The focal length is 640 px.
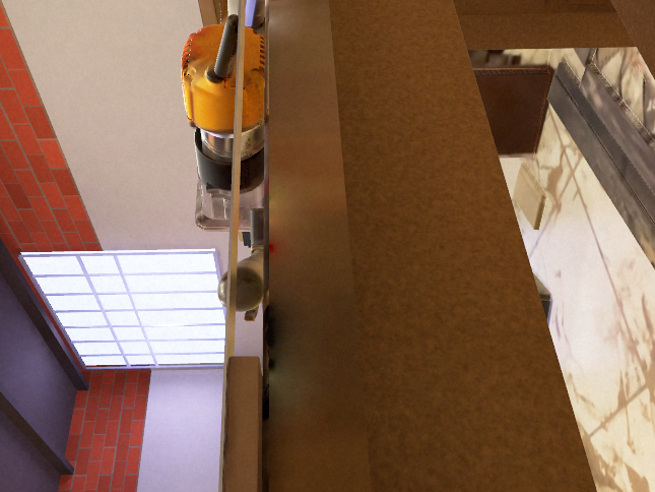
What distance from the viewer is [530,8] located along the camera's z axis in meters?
0.853

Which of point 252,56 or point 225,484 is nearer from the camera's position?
point 225,484

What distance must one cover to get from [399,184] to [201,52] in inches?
9.50

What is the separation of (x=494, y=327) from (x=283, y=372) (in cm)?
10.5

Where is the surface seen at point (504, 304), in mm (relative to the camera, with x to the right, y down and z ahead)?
(79, 26, 294)

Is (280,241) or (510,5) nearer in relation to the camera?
(280,241)

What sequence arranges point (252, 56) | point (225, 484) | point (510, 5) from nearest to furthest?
point (225, 484) < point (252, 56) < point (510, 5)

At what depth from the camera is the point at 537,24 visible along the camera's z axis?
861 mm

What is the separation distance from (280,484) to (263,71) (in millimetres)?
362

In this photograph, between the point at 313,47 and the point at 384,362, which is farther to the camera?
the point at 313,47

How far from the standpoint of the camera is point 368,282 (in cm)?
29.8

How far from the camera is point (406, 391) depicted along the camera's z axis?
266 millimetres

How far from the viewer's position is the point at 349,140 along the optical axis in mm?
355

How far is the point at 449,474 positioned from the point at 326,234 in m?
0.106

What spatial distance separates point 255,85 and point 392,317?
27.2 centimetres

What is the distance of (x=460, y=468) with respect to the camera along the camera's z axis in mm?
248

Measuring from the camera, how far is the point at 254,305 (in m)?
0.294

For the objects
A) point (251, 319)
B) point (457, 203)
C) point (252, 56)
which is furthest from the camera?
point (251, 319)

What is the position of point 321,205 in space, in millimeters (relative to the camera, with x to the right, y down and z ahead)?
(-3, -17, 278)

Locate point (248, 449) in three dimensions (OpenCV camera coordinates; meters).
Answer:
(-0.026, 0.066, 0.206)

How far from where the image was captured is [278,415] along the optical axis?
0.223 meters

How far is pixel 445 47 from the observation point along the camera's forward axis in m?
0.408

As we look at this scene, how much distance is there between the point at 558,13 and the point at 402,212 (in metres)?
0.650
